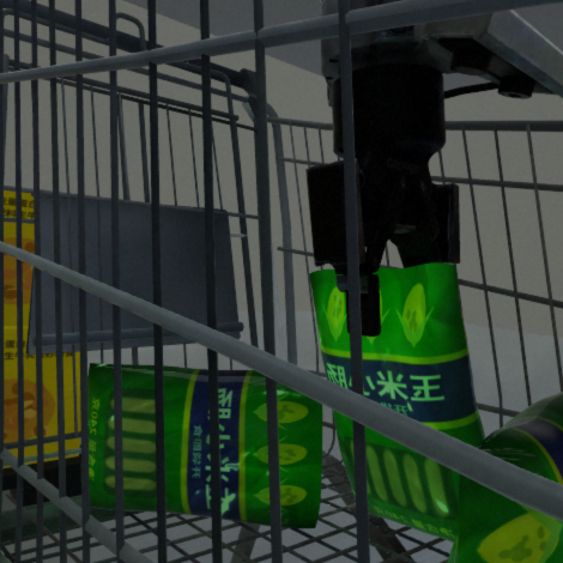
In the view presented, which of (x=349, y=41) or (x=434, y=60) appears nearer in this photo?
(x=349, y=41)

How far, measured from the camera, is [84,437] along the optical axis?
0.217 metres

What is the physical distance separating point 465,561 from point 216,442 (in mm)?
79

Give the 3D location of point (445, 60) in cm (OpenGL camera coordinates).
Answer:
(10.0, 13.5, -32.1)

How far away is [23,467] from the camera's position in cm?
27.2

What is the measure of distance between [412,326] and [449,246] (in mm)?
94

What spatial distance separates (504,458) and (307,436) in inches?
9.51

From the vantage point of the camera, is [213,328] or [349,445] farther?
[349,445]

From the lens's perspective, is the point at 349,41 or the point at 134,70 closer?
the point at 349,41

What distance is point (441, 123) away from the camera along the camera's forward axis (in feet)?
1.103

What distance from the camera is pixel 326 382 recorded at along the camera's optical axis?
121 mm

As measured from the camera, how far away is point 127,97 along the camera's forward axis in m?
0.625

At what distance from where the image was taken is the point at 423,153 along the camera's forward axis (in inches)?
14.24

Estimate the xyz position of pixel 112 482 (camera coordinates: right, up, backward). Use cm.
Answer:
(-12.6, -14.9, -41.3)

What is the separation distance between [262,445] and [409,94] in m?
0.258

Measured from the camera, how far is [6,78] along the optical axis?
0.292 m

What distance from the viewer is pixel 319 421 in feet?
1.316
